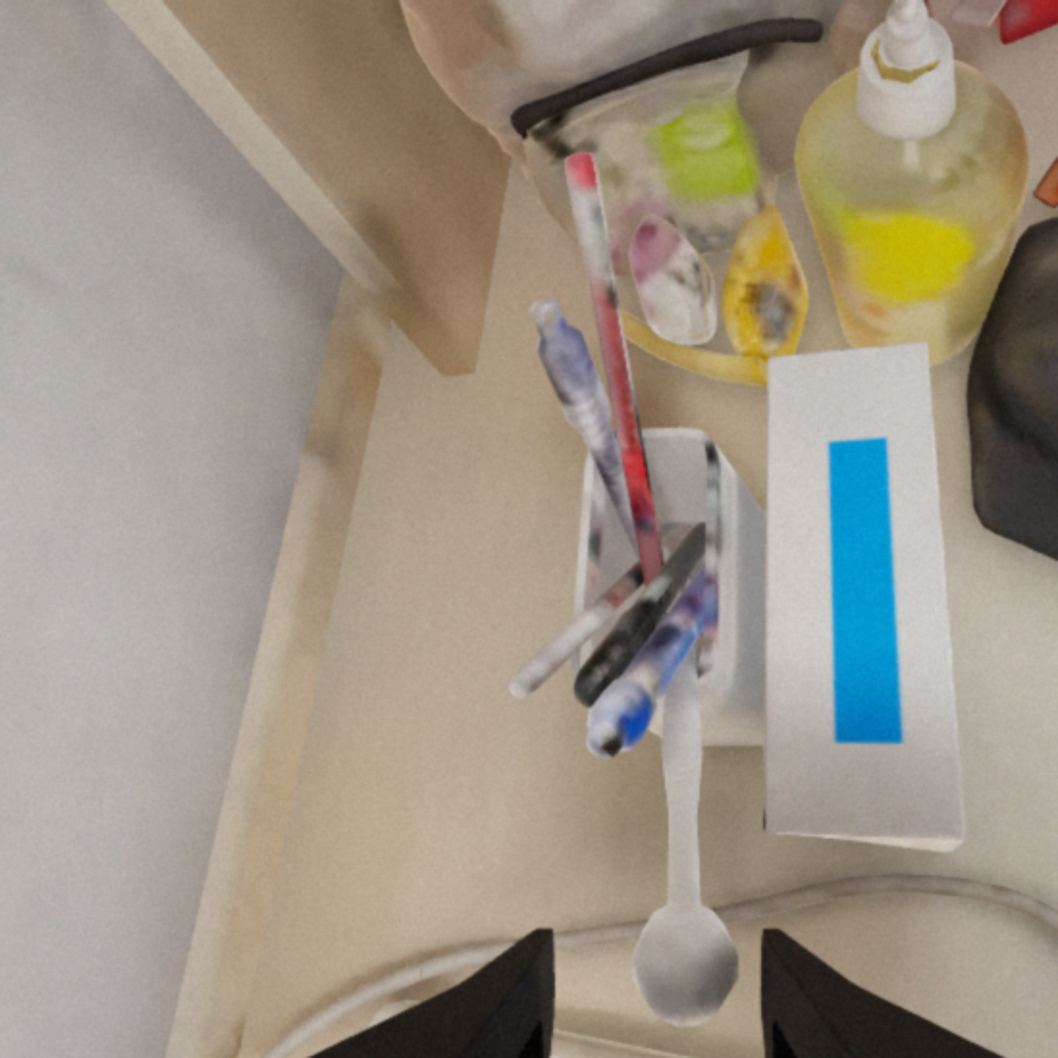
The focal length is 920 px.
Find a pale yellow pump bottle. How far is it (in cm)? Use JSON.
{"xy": [966, 195], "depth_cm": 29.4}
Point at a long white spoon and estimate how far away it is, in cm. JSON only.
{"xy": [685, 978], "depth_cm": 13.7}
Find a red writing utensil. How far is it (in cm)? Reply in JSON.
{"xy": [584, 218], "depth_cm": 25.4}
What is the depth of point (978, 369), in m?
0.35
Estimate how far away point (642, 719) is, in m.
0.20
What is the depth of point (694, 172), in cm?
39.0
